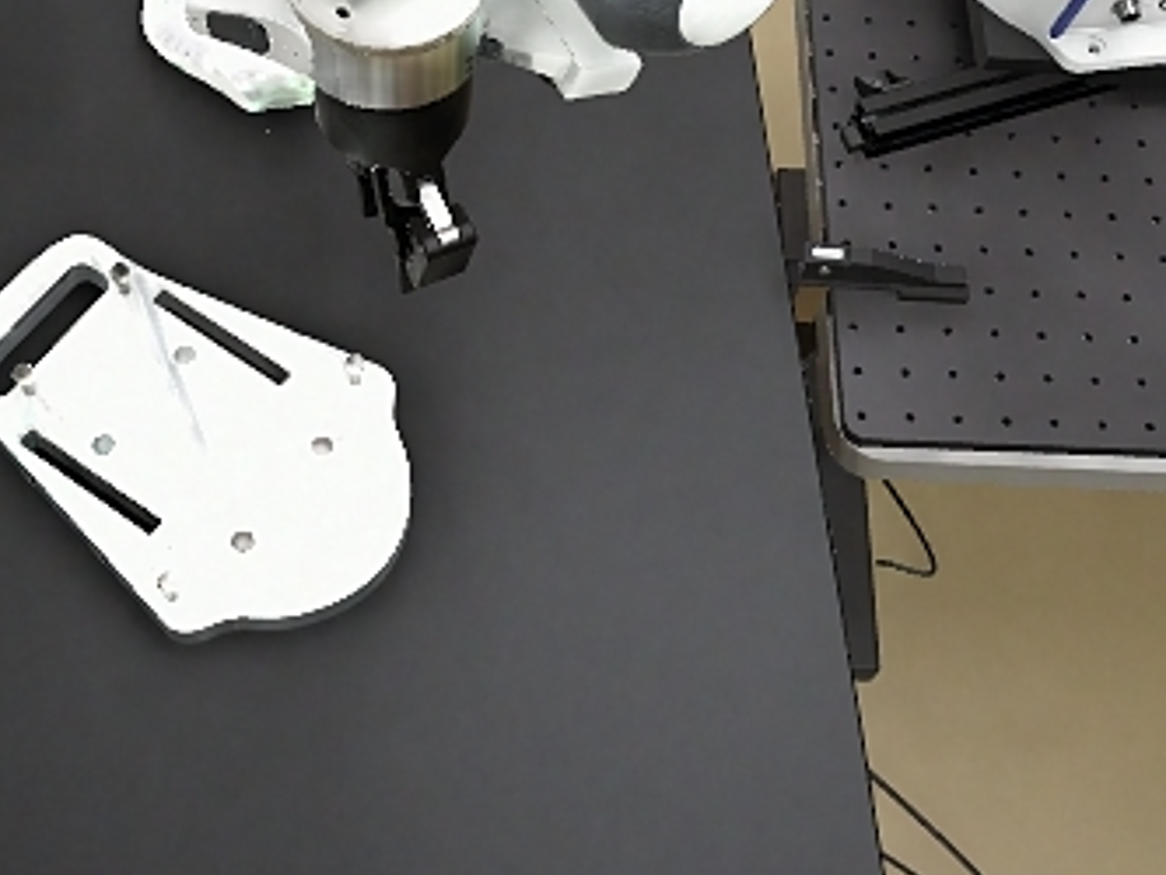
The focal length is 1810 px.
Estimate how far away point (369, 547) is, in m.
1.002
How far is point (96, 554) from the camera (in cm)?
100.7
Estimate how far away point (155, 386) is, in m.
1.040
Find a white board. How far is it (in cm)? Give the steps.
Position in the image: (239, 533)
Endpoints: (84, 540), (299, 332)
Size in the image = √((299 − 84)² + (540 − 332)²) = 299 px
Physical size ≈ 16.8 cm
Depth = focal length × physical size ÷ size in the image = 1810 × 16.8 ÷ 299 = 101.7 cm
